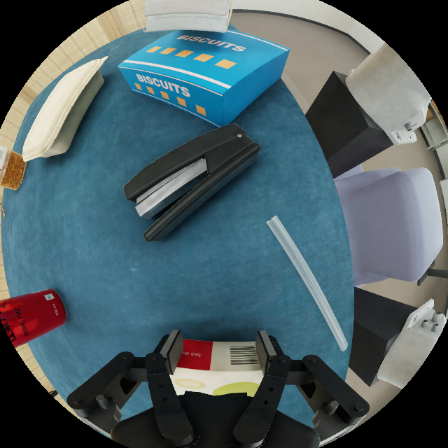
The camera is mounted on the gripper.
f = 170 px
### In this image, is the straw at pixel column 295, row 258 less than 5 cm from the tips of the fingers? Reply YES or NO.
NO.

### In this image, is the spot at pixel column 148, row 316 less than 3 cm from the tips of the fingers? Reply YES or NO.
NO.

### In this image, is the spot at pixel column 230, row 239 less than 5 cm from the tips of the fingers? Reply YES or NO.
NO.

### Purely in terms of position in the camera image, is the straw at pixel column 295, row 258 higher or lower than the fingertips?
Higher.

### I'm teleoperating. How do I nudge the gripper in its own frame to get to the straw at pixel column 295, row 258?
Right by 6.6 cm, up by 7.0 cm, forward by 1.3 cm.

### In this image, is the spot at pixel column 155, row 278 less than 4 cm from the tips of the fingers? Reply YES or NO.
NO.

